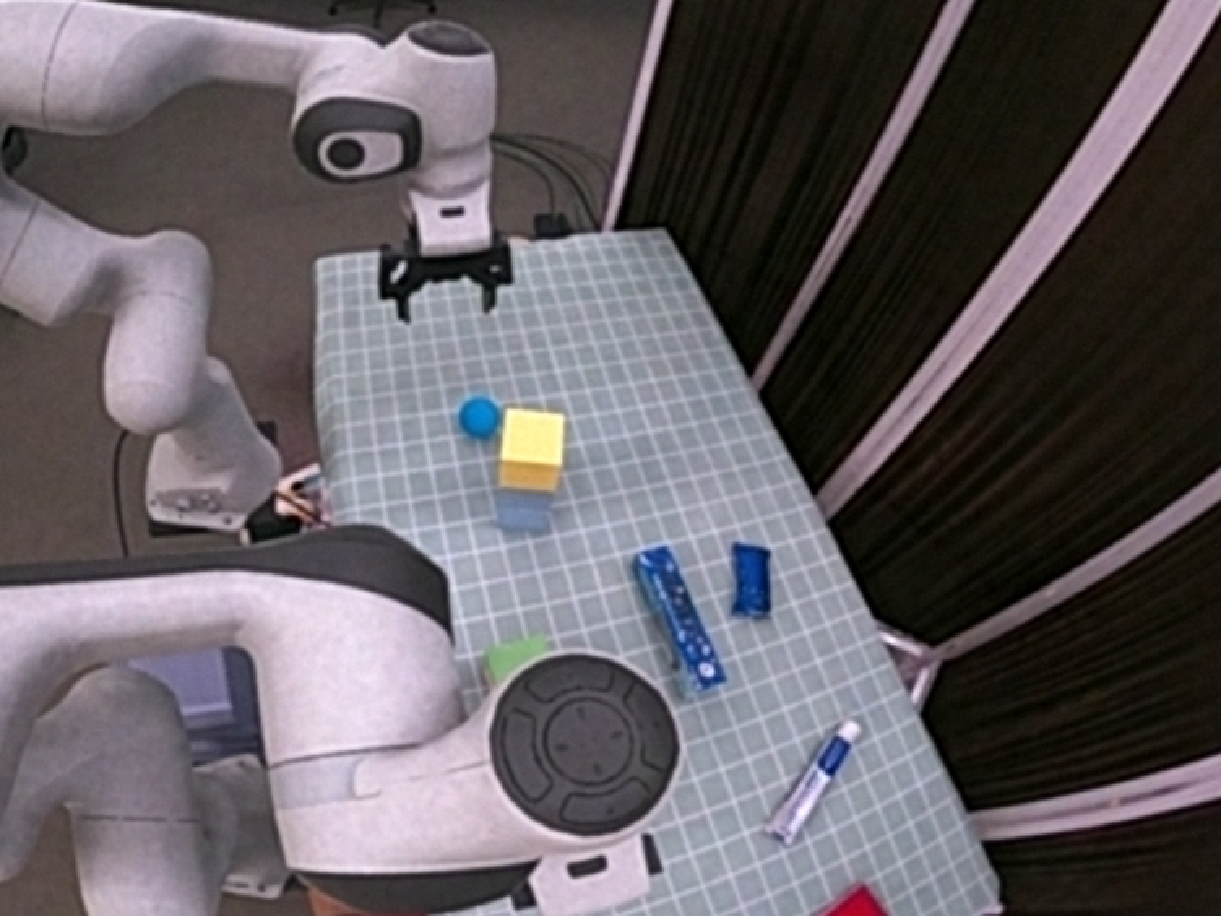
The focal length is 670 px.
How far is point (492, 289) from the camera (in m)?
0.72
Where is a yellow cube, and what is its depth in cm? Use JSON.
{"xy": [528, 429], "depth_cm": 79.1}
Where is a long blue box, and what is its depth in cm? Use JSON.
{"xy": [674, 609], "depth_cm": 84.9}
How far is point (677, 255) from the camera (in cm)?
135.5
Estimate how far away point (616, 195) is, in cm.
133.9
